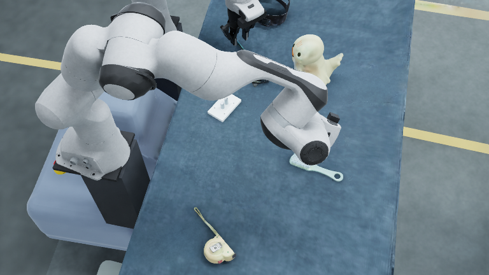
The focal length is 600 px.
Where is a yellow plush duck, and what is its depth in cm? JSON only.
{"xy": [307, 55], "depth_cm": 180.7}
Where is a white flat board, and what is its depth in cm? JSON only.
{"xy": [221, 108], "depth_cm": 191.0}
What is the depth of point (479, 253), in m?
2.432
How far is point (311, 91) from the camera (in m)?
1.371
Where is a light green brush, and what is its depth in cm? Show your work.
Position in the image: (302, 165)
Edges: (290, 158), (341, 179)
Span in the image = sqrt((341 - 290)**2 + (179 - 158)**2) = 55 px
True span ~ 16.3 cm
Distance = focal length * true span / span in the image = 600 * 16.3 / 55 = 177.8 cm
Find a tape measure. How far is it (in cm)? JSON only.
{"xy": [214, 246], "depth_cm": 163.2}
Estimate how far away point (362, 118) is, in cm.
188.6
